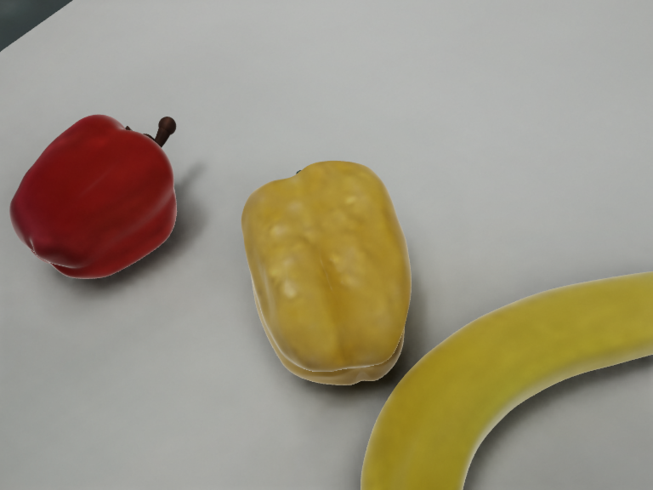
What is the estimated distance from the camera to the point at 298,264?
238 millimetres

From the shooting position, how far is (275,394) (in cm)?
26.8

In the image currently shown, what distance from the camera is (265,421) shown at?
0.261 m

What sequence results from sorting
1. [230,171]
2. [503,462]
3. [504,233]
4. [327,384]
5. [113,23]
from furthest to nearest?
[113,23] > [230,171] > [504,233] > [327,384] > [503,462]

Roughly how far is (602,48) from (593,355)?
246 mm

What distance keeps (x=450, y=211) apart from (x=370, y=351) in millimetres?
118

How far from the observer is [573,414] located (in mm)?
257

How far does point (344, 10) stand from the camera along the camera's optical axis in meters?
0.439

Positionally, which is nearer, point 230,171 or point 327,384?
point 327,384

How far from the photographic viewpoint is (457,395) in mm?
224

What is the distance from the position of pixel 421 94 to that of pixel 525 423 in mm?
213

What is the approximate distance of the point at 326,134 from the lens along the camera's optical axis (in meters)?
0.364

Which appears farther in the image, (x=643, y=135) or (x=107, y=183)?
(x=643, y=135)

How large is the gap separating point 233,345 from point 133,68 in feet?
0.741

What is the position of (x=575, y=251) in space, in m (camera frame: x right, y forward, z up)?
(0.125, 0.306, -0.003)

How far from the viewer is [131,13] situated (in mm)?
449

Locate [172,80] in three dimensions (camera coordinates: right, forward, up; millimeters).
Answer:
(-102, 400, 108)
